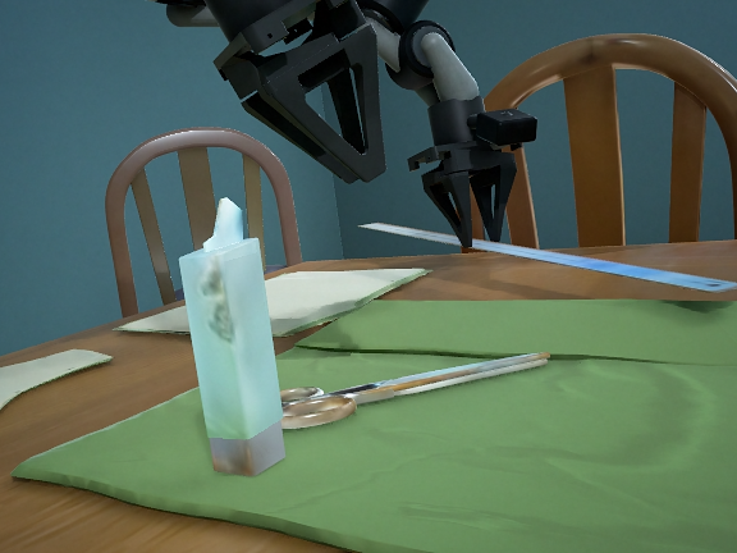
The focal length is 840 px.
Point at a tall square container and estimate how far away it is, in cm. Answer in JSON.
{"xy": [262, 447], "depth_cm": 40.7}
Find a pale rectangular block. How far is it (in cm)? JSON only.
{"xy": [233, 347], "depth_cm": 39.2}
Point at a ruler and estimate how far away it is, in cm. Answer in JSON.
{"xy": [627, 269], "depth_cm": 65.0}
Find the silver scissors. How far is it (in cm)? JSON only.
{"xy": [311, 397], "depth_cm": 49.6}
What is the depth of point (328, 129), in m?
0.449
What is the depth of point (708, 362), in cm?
48.0
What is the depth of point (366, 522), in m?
0.337
